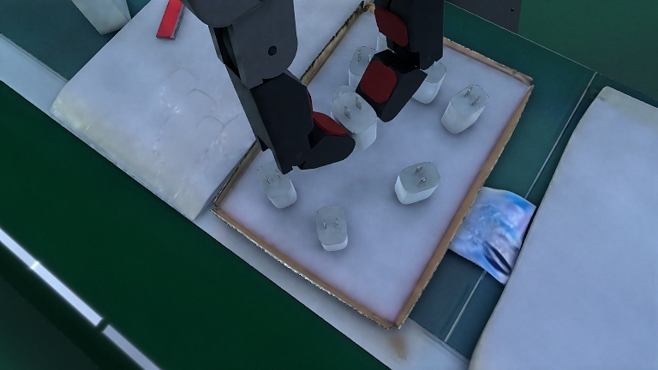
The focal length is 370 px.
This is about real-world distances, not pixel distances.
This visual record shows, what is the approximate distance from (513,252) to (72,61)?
0.648 m

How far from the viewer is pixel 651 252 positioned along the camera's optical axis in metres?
0.396

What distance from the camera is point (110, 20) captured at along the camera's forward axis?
1.736 feet

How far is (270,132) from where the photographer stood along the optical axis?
0.825 ft

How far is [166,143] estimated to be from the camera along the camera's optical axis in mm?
472

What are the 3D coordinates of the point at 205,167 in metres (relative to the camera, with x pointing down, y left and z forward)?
(-0.022, 0.155, 0.459)

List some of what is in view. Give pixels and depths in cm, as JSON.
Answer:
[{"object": "red block", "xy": [167, 27], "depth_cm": 52.0}, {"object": "white power adapter", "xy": [327, 235], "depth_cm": 37.4}]

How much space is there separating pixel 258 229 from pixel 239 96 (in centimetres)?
20.5

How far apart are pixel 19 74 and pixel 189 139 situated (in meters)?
0.296

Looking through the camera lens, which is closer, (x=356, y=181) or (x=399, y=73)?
(x=399, y=73)

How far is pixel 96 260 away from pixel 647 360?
0.618m

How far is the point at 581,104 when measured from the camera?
1.535 feet

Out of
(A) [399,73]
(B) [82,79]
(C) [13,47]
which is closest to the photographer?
(A) [399,73]

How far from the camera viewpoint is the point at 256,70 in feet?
0.693

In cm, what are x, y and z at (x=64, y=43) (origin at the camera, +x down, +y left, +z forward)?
(-21.1, 39.4, 54.6)

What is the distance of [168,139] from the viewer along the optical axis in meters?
0.474

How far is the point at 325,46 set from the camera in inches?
19.18

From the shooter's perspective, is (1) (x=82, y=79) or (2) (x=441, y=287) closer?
(2) (x=441, y=287)
